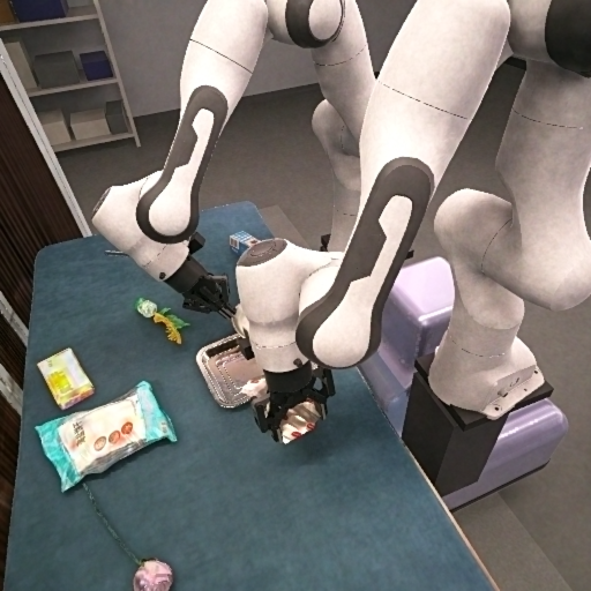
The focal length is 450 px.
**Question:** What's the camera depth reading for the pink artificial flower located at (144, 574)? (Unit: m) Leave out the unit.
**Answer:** 0.642

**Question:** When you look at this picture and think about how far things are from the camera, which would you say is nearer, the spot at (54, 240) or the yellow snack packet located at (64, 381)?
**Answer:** yellow snack packet located at (64, 381)

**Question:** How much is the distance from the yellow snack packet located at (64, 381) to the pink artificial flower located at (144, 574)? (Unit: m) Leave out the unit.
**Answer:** 0.464

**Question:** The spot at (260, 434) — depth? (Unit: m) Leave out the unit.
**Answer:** 0.852

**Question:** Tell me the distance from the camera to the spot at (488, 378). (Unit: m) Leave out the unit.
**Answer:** 0.791

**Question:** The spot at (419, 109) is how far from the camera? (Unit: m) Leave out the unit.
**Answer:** 0.437

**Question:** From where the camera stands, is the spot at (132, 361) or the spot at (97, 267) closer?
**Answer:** spot at (132, 361)

